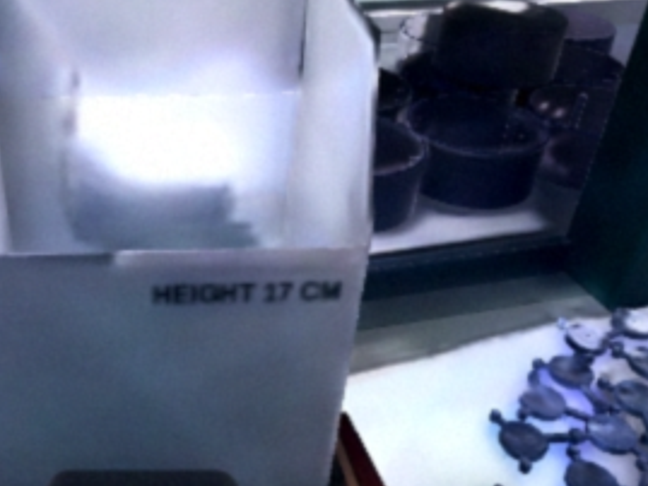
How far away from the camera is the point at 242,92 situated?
160 millimetres

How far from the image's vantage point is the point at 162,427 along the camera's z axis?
5.16 inches

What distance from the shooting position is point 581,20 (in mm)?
724

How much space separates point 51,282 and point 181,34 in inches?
2.66

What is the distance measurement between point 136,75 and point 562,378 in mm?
269

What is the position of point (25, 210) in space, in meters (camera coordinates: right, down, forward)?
(-0.072, -0.008, 0.165)

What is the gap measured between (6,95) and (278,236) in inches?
2.95

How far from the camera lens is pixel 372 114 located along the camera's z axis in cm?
11.0

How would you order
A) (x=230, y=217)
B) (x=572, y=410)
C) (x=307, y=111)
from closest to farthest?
(x=307, y=111) < (x=230, y=217) < (x=572, y=410)

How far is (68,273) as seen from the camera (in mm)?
107

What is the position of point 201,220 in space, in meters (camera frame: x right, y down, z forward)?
(-0.031, -0.006, 0.177)

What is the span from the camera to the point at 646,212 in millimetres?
380

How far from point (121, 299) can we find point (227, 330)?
19 mm

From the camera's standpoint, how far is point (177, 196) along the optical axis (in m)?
0.172

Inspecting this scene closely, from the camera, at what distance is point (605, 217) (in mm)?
404

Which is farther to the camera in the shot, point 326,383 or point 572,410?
point 572,410
